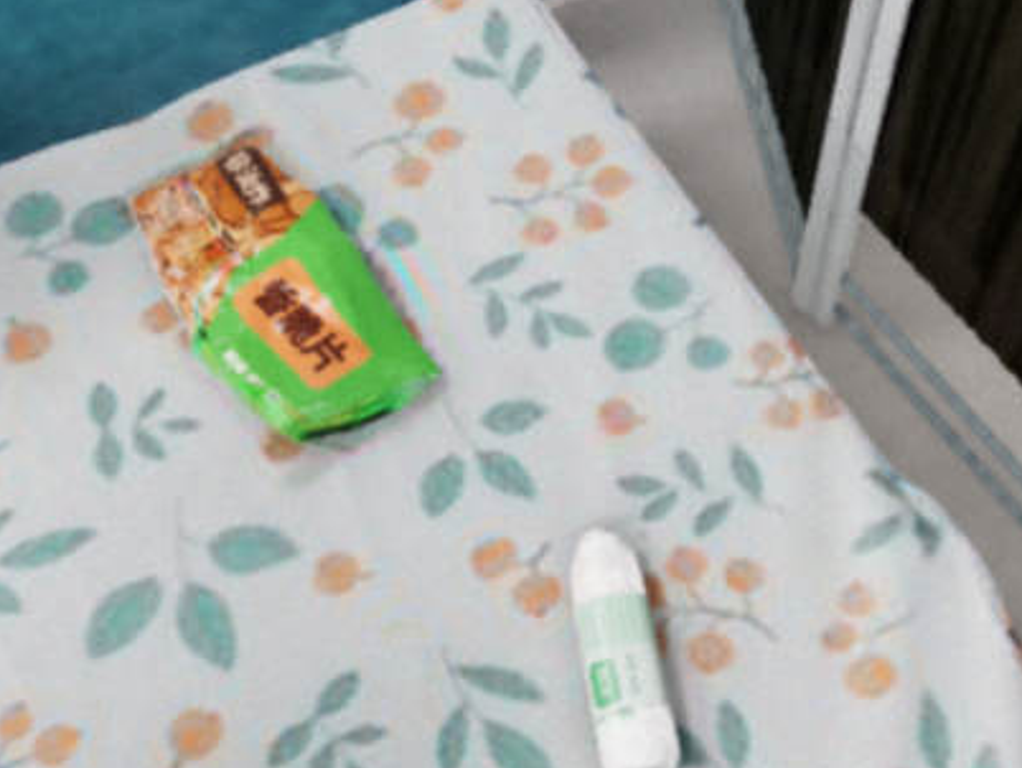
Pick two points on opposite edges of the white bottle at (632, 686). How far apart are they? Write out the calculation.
True size ≈ 3.7 cm
Edge pixels: (589, 696), (665, 680)
Size in pixels = sqrt((665 - 589)^2 + (696 - 680)^2) = 78 px
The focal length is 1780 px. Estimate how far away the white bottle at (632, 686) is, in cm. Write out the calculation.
Depth = focal length * true size / size in pixels = 1780 * 3.7 / 78 = 84.4 cm
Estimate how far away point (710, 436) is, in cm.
95.2
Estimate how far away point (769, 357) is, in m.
0.980
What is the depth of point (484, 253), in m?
1.009
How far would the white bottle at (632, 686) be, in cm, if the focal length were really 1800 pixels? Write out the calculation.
Depth = focal length * true size / size in pixels = 1800 * 3.7 / 78 = 85.4 cm
